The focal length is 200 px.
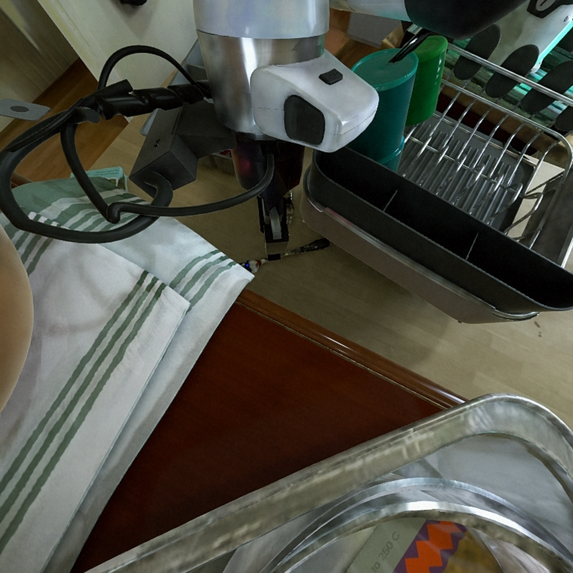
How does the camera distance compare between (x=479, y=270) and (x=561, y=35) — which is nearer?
(x=479, y=270)

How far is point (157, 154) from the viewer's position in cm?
13.0

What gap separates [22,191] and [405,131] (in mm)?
571

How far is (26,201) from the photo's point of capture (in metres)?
0.184

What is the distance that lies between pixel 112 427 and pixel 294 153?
0.851ft

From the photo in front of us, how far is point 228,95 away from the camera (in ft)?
0.446

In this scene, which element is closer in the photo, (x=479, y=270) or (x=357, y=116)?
(x=357, y=116)

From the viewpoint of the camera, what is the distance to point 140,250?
0.578 ft

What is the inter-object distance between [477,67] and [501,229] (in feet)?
0.867

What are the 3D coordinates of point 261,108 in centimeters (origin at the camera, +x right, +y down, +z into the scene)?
(-1.7, -12.1, 13.4)

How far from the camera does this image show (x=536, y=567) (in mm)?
94

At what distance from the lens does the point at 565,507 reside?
103 millimetres

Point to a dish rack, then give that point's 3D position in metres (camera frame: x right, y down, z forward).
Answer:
[456,178], at (0.316, -0.200, 0.364)

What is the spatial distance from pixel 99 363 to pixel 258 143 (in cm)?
21.3

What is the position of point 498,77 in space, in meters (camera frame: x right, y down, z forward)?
(0.339, -0.334, 0.313)

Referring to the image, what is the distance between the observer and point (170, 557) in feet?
0.269

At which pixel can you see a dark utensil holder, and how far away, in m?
(349,174), 0.242 m

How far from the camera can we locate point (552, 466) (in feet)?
0.344

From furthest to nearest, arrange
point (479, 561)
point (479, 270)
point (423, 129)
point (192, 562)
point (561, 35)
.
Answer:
point (561, 35), point (423, 129), point (479, 270), point (479, 561), point (192, 562)
